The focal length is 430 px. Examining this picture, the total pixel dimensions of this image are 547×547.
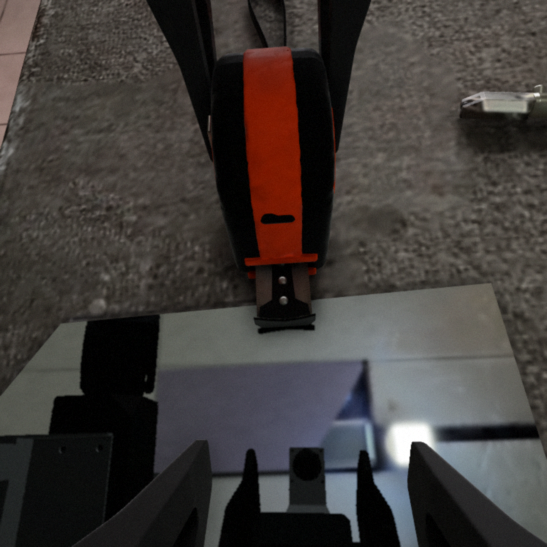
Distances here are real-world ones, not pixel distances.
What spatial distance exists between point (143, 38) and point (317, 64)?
0.16 m

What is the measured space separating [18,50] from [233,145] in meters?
1.65

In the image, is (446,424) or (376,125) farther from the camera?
(376,125)

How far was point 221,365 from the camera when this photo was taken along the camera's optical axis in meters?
0.16

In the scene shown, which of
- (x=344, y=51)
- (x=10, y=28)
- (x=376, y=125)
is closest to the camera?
(x=344, y=51)

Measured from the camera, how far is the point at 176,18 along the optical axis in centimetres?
12.7

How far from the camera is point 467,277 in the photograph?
0.17 meters

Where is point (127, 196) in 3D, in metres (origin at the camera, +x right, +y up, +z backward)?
(-0.069, 0.037, -0.203)

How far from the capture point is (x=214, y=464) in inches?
5.90

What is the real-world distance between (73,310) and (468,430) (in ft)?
0.53

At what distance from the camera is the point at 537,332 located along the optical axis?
0.539 ft

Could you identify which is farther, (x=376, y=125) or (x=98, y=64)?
(x=98, y=64)

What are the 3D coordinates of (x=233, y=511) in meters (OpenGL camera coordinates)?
(-0.014, -0.080, -0.144)

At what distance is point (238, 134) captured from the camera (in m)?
0.13

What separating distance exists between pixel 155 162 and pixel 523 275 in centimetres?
17.2

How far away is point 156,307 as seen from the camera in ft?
0.59

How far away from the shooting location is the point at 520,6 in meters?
0.23
